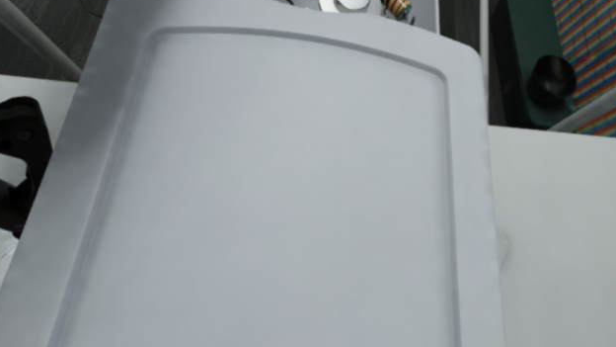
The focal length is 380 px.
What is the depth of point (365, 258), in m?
0.150
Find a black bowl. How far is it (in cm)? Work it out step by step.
Position in the image: (561, 76)
Endpoints: (532, 70), (574, 91)
Size in the image = √((574 − 532)² + (91 − 70)²) = 47 px
True size ≈ 14.4 cm
Depth = focal length × true size ÷ size in the image = 380 × 14.4 ÷ 47 = 116.4 cm
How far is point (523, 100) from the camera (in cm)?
121.5
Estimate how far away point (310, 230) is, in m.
0.150
